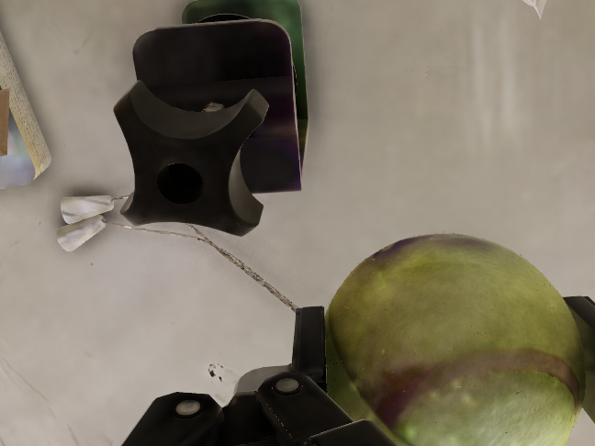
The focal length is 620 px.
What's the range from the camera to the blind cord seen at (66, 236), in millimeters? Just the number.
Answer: 275
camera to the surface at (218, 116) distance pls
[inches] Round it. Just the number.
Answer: 6
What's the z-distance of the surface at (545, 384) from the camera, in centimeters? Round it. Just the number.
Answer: 13
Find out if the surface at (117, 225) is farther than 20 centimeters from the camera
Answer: yes
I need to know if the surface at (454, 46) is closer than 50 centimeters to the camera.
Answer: yes
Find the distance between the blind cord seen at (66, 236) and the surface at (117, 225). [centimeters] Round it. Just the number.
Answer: 2
